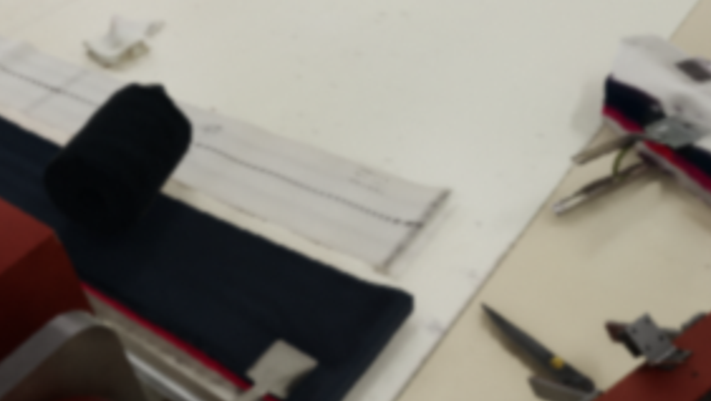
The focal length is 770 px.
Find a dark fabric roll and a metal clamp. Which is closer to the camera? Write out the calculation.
Dark fabric roll: pixel (124, 185), depth ≈ 91.7 cm
Metal clamp: pixel (276, 364), depth ≈ 80.6 cm
Compare the depths: 80.6 < 91.7
Closer: metal clamp
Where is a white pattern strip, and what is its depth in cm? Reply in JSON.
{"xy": [331, 205], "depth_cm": 100.8}
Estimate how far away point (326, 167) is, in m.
1.071
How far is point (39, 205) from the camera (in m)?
1.064
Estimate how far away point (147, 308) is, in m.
0.886
